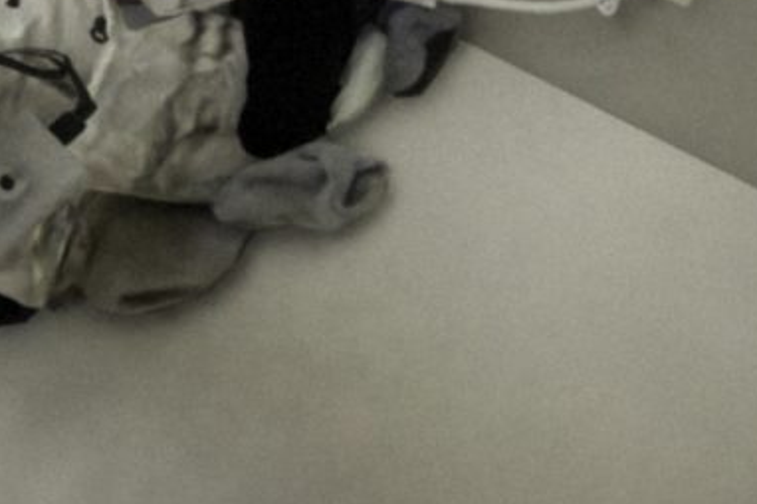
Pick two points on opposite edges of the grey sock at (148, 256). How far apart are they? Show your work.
Physical size ≈ 9.5 cm
Endpoints: (65, 243), (229, 270)
Size in pixels = √((229 − 65)² + (270 − 243)²) = 166 px
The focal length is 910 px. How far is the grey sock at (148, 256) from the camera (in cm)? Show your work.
Depth = focal length × physical size ÷ size in pixels = 910 × 9.5 ÷ 166 = 52.1 cm
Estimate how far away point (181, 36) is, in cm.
53.8
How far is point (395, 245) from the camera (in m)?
0.549
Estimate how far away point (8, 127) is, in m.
0.350
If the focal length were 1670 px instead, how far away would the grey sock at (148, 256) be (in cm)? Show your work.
Depth = focal length × physical size ÷ size in pixels = 1670 × 9.5 ÷ 166 = 95.6 cm
